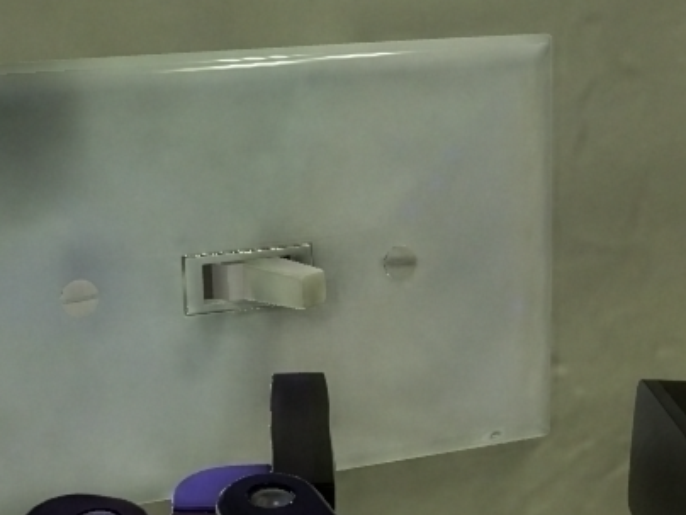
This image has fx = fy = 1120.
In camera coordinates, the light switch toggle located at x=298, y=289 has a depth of 19.3 cm.
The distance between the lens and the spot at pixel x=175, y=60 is 19.1 cm.
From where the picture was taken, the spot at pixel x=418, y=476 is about 23.1 cm away.
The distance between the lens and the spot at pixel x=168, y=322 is 19.9 cm.
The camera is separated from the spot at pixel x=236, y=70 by 19.3 cm.
